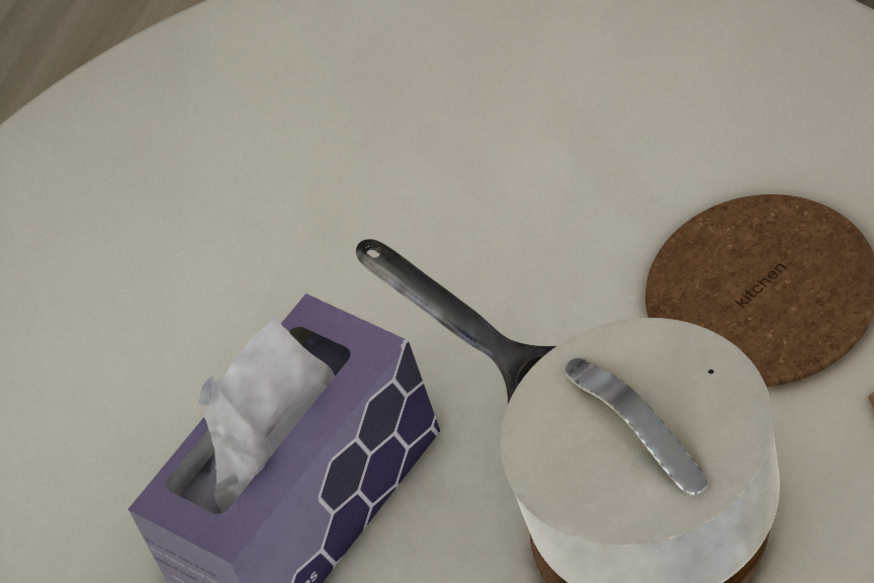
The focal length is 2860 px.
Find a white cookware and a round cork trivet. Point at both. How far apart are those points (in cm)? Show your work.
White cookware: at (606, 443), depth ≈ 210.6 cm
Round cork trivet: at (786, 315), depth ≈ 229.3 cm
Difference across the image ≈ 17.6 cm
Depth difference = 229.3 - 210.6 = 18.7 cm
Distance = √(difference across the image² + depth difference²) = √(17.6² + 18.7²) = 25.7 cm
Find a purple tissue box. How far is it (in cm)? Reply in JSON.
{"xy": [274, 412], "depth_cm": 217.0}
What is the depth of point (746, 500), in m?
2.076
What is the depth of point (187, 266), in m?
2.447
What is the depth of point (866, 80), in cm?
243.9
